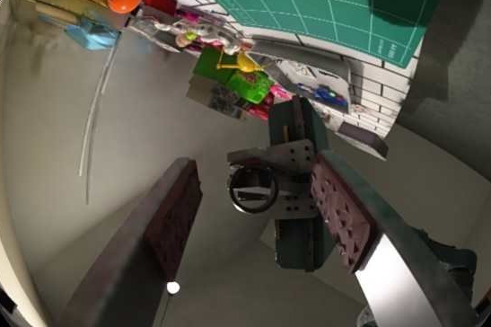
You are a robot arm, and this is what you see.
Input: Identify the one closer to the camera: the metal tray at (331,83) or the black ring at (270,202).
Output: The black ring.
Input: I want to know how far the metal tray at (331,83) is from the green cutting mat at (341,3).
Output: Approximately 334 millimetres.
Input: the black ring at (270,202), width
Output: Approximately 22 millimetres.
Input: Estimate how far from the lens the green cutting mat at (341,3) is.
Output: Approximately 159 millimetres.
